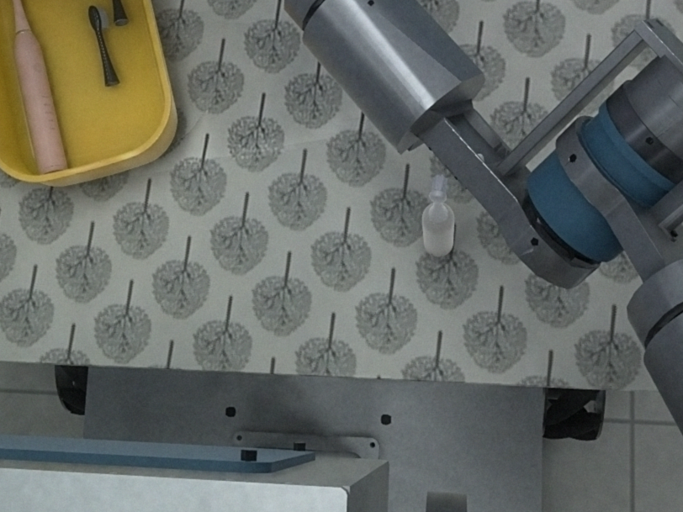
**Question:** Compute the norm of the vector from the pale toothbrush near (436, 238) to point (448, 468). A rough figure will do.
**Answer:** Taking depth into account, the pale toothbrush near (436, 238) and point (448, 468) are 56 centimeters apart.

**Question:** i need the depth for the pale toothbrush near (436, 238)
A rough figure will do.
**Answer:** The camera is separated from the pale toothbrush near (436, 238) by 88 centimeters.

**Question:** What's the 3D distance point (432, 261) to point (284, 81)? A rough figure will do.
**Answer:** From point (432, 261) to point (284, 81) it is 20 centimeters.

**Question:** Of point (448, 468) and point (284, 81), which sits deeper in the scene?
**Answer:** Seen from the camera, of point (448, 468) and point (284, 81) the further one is point (448, 468).

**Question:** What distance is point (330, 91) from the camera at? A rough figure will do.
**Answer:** Measured from the camera, point (330, 91) is 101 centimeters away.

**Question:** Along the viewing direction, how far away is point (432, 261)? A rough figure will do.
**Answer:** From the look of it, point (432, 261) is 98 centimeters from the camera.

